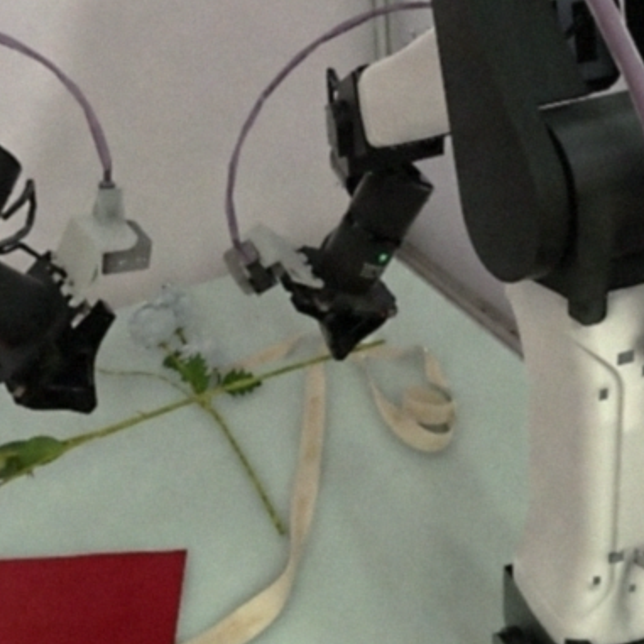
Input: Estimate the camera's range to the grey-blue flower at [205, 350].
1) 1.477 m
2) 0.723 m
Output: 2) 0.723 m
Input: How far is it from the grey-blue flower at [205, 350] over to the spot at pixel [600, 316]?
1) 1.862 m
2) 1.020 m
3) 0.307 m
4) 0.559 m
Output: 4) 0.559 m
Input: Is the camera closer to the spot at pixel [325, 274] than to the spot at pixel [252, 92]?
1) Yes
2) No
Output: 1) Yes
